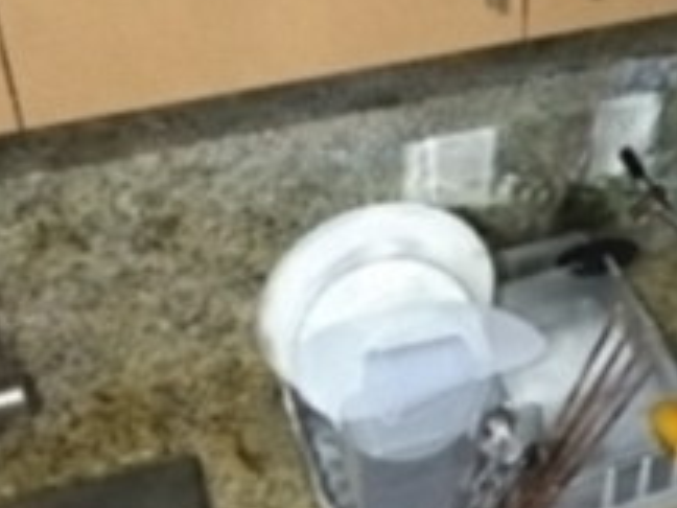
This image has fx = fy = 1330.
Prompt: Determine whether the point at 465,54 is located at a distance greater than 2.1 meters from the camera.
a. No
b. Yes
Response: a

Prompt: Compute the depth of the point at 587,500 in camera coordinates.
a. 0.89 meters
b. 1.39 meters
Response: b

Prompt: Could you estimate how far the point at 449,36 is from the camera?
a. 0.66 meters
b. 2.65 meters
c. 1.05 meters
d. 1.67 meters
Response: c

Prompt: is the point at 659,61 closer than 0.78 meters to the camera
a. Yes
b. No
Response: b

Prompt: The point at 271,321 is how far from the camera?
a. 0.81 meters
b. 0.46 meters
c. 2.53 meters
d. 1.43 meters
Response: d

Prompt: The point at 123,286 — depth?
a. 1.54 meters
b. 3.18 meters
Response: a

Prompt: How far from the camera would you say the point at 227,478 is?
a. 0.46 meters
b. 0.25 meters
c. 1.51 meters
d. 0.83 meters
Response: c

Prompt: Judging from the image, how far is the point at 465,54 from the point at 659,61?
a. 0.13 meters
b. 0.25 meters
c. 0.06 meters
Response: b

